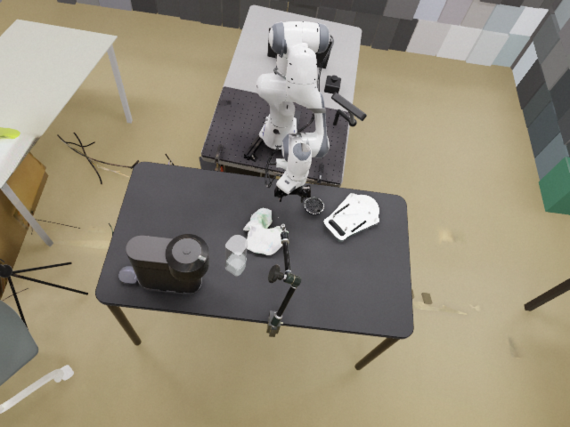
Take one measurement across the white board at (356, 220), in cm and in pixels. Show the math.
Actual size ~ 16.1 cm
Edges: (340, 205), (365, 229)
Apparent size = sqrt((365 - 340)**2 + (229 - 205)**2) = 35 px
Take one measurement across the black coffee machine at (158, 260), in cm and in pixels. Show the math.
Actual size ~ 27.9 cm
Edges: (129, 258), (209, 266)
Apparent size = sqrt((209 - 129)**2 + (266 - 258)**2) = 80 px
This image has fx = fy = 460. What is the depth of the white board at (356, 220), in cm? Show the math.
Distance = focal length * actual size / apparent size = 460 * 16.1 / 35 = 211.6 cm
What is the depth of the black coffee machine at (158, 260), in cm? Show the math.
Distance = focal length * actual size / apparent size = 460 * 27.9 / 80 = 160.4 cm
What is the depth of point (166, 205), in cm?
207.1
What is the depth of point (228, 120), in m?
2.341
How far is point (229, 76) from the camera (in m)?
2.515
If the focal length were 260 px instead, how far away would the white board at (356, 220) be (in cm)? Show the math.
Distance = focal length * actual size / apparent size = 260 * 16.1 / 35 = 119.6 cm
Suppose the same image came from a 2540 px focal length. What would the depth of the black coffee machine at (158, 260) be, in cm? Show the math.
Distance = focal length * actual size / apparent size = 2540 * 27.9 / 80 = 885.8 cm
